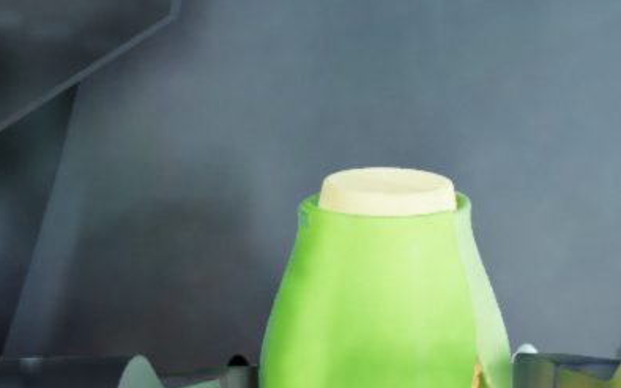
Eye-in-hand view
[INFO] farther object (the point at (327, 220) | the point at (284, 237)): The point at (284, 237)
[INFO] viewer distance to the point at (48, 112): 10.0 in
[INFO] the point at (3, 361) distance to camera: 5.1 in
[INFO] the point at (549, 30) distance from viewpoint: 9.6 in
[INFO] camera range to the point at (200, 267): 10.0 in
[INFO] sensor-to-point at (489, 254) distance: 9.8 in
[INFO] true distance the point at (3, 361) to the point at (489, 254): 5.6 in
